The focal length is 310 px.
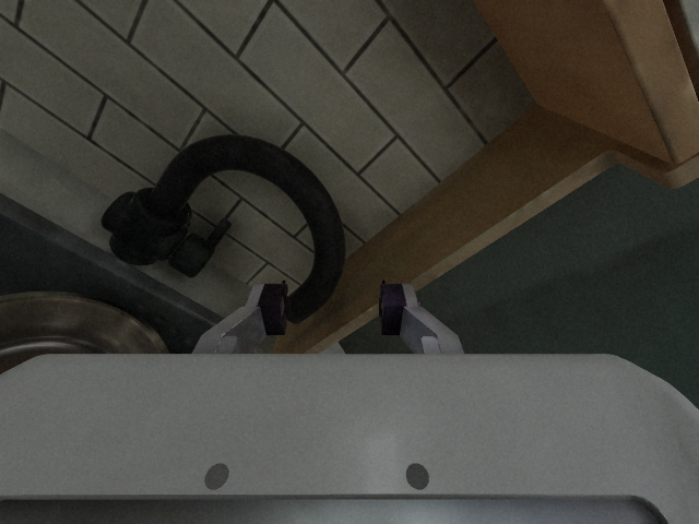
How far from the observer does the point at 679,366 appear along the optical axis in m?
0.33

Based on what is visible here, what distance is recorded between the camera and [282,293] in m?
0.14

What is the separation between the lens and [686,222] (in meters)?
0.24

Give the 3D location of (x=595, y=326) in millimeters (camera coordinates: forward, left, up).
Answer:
(325, -259, -68)

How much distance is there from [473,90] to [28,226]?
280 millimetres

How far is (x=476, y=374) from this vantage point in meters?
0.09

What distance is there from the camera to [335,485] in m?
0.07

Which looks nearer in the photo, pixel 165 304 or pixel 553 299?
pixel 165 304

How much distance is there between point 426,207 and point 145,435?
7.55 inches

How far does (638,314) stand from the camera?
304mm

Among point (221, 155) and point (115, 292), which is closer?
point (221, 155)

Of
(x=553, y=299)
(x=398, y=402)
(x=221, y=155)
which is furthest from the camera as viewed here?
(x=553, y=299)

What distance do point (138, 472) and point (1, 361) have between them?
0.678ft

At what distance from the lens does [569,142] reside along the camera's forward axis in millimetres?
149

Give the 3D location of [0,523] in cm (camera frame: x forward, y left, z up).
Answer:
(6.5, 7.3, -5.5)

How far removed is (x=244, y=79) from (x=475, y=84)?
0.14 m

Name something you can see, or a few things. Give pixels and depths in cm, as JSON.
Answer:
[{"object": "faucet", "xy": [329, 224], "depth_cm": 17.8}, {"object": "tap lever", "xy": [199, 252], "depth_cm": 22.1}]

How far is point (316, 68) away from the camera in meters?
0.18
